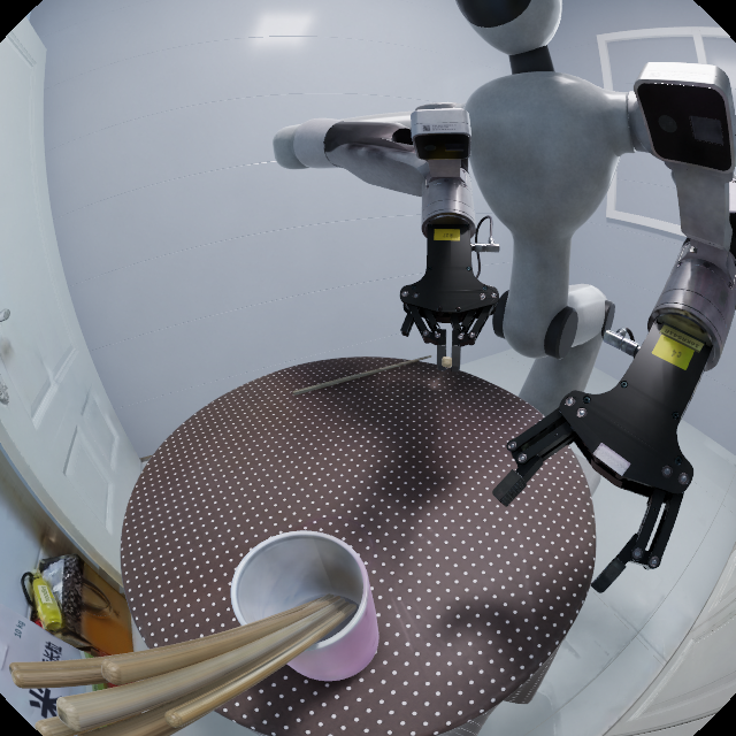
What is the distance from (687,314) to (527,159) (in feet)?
1.258

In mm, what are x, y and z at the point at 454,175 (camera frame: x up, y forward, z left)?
(177, 270, -80)

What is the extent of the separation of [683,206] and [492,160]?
1.365ft

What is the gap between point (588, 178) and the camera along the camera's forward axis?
1.180 ft

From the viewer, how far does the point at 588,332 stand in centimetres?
66.1

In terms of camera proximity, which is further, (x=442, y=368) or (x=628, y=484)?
(x=442, y=368)

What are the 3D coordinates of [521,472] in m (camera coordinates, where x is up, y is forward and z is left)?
(-0.058, 0.170, -0.086)

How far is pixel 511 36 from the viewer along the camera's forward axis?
301mm

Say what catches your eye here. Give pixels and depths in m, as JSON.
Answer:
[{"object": "tan wooden chopstick", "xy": [171, 657], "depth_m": 0.055}, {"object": "pale wooden chopstick", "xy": [175, 689], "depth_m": 0.046}]

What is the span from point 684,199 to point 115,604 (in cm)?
140.4

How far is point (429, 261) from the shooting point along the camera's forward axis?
30.2cm

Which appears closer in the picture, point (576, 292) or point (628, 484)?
point (628, 484)

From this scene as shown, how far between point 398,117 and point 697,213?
0.595 metres

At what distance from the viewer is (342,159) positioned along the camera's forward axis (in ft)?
1.367

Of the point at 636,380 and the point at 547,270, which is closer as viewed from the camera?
the point at 636,380

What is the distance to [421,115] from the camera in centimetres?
18.7

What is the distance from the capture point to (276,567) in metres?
0.204

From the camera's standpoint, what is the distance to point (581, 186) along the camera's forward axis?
37.1cm
